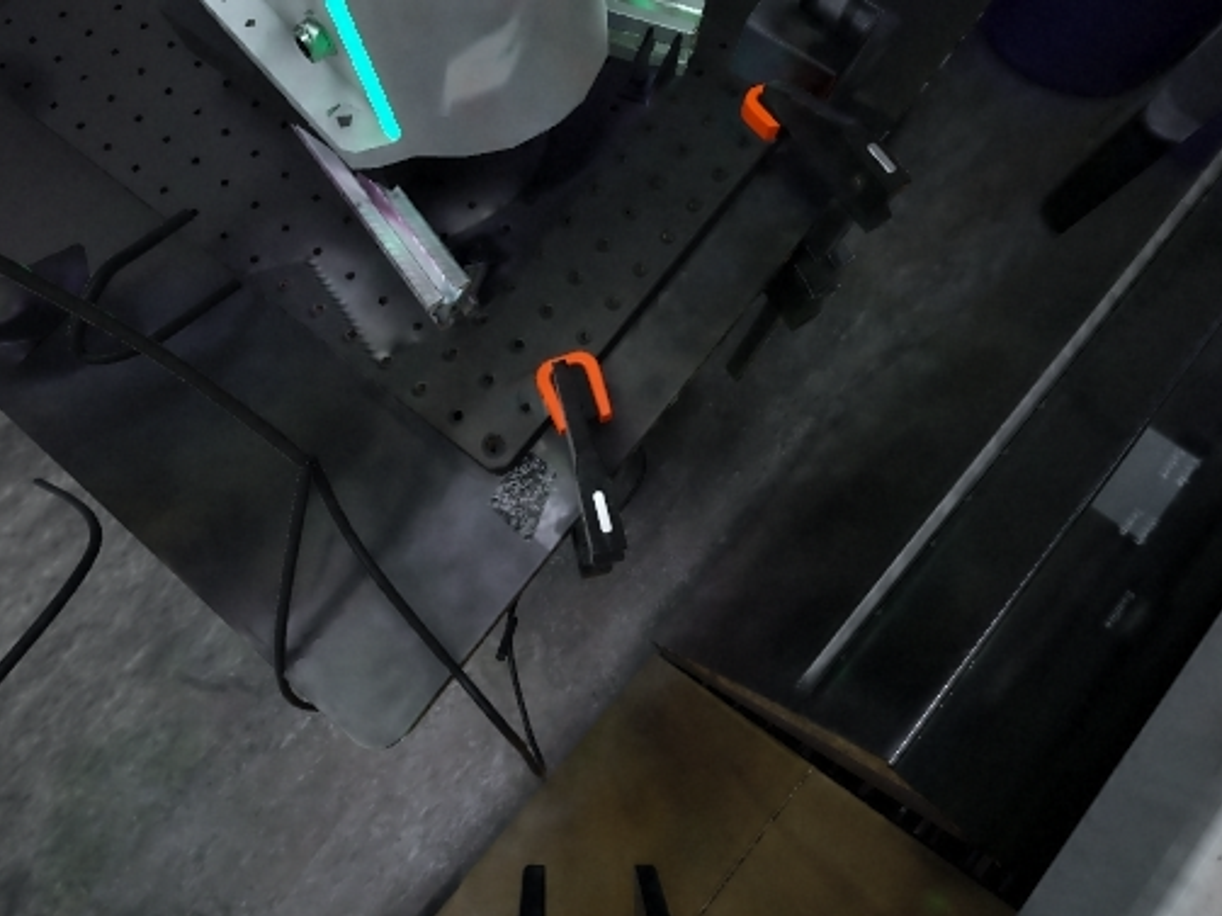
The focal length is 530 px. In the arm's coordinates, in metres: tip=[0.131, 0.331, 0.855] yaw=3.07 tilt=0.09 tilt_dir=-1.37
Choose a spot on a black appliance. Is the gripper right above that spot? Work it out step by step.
Black appliance: at (1043, 530)
Spot straight below the gripper: (574, 640)
Error right in the image: about 0.185 m
Error up in the image: about 0.114 m
Image right, in the arm's axes = (cos(yaw), sin(yaw)) = (cos(3.07), sin(3.07)) = (-0.997, 0.072)
Image up, in the arm's axes = (-sin(yaw), cos(yaw)) = (-0.072, -0.997)
Move = error right * image right + error up * image up = 0.185 * (-0.997, 0.072) + 0.114 * (-0.072, -0.997) = (-0.193, -0.100) m
New position = tip + move = (0.131, 0.331) + (-0.193, -0.100) = (-0.062, 0.231) m
Distance to move = sqrt((-0.193)^2 + (-0.100)^2) = 0.217 m
Lined up (within 0.02 m)? 0.217 >= 0.02, so no
